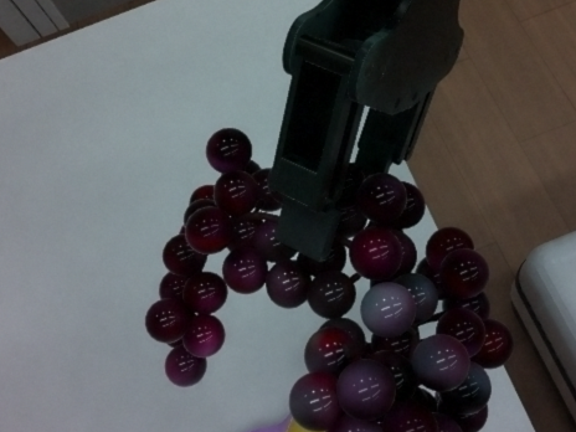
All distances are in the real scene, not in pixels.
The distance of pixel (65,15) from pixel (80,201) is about one hundred twenty-three centimetres.
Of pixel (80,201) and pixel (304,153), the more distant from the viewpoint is pixel (80,201).
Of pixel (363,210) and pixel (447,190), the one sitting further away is pixel (447,190).
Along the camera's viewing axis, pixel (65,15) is one hundred seventy-one centimetres out.
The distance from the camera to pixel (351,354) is twenty-one centimetres.
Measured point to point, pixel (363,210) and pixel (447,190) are one hundred twenty-one centimetres apart.
